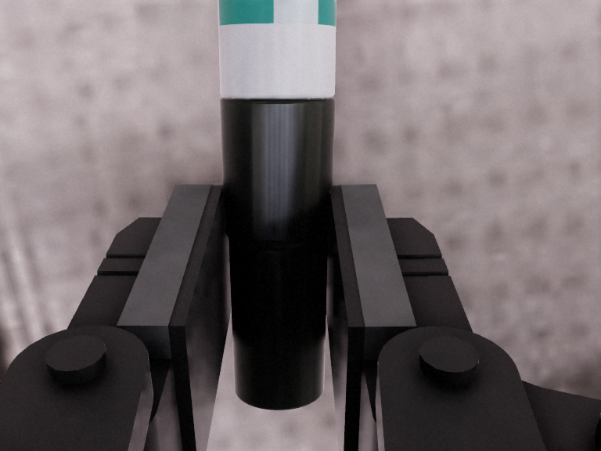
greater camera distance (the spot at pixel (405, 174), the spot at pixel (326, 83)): The spot at pixel (405, 174).
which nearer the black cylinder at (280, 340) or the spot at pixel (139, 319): The spot at pixel (139, 319).
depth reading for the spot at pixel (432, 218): 5.5 inches.
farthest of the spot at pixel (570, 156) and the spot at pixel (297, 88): The spot at pixel (570, 156).
